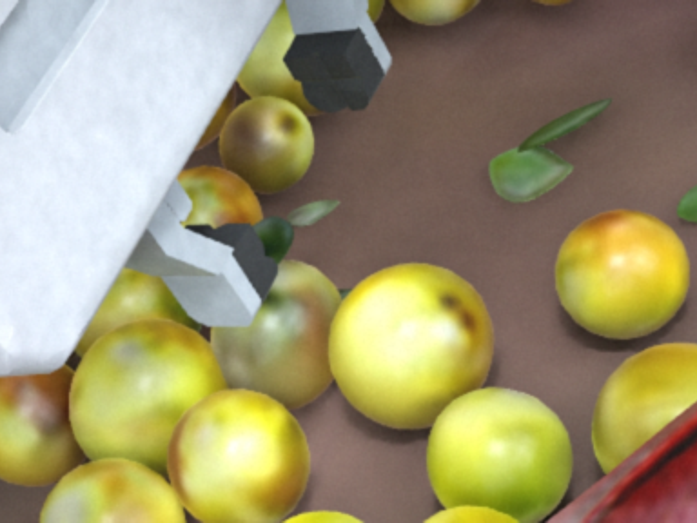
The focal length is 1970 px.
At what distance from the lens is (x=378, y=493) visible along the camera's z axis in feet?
1.588

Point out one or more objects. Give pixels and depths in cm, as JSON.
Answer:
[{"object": "round yellow fruit", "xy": [422, 336], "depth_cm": 46.8}]

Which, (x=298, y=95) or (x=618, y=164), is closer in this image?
(x=618, y=164)

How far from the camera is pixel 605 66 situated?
0.575 metres

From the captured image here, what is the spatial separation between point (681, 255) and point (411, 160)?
121 millimetres

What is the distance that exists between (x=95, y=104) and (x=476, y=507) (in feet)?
0.419

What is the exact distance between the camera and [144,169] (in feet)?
1.247

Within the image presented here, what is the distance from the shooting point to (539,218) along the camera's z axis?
21.13 inches

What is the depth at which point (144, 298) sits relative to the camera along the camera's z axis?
0.529 m

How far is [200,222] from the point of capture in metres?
0.544

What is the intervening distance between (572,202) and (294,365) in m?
0.095

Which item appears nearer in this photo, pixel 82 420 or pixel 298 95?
pixel 82 420

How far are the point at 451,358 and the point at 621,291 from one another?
44 mm

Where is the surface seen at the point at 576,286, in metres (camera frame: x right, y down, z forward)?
(0.055, 0.006, 0.474)

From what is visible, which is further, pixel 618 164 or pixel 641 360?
pixel 618 164

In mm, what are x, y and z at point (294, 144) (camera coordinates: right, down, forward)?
(-16, -34, 572)

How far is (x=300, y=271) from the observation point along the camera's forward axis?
0.504m

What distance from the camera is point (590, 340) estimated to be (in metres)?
0.495
